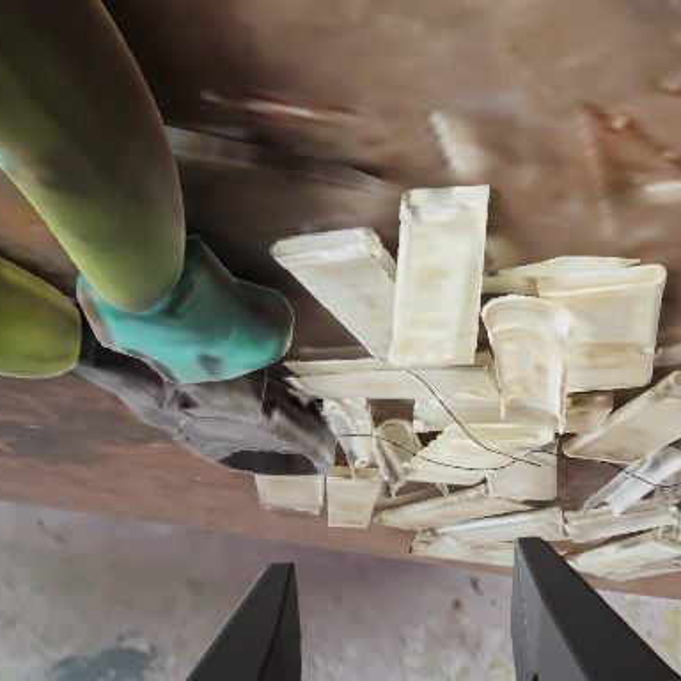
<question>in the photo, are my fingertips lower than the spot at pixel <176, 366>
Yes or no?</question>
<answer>Yes.</answer>
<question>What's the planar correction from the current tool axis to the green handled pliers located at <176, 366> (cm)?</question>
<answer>To point right at the green handled pliers located at <176, 366>, I need to shift 3.4 centimetres to the left and 0.3 centimetres up.</answer>
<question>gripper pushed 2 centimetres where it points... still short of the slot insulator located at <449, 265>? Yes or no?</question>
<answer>Yes</answer>
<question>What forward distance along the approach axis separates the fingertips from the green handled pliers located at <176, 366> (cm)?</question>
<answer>Moving straight along its axis, the tool tip reaches the level of the green handled pliers located at <176, 366> after 4.7 centimetres.</answer>
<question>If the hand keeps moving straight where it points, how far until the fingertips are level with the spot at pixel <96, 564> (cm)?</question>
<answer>The forward offset of the spot at pixel <96, 564> from the gripper's fingertips along the gripper's axis is 18.0 centimetres.</answer>
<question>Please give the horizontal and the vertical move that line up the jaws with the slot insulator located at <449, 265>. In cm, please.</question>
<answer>To point right at the slot insulator located at <449, 265>, I need to shift 0.8 centimetres to the right and 2.4 centimetres up.</answer>
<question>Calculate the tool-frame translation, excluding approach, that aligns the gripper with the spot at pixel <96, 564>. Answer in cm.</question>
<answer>The sideways and vertical offset from the gripper's axis to the spot at pixel <96, 564> is 10.2 centimetres to the left and 15.9 centimetres down.</answer>
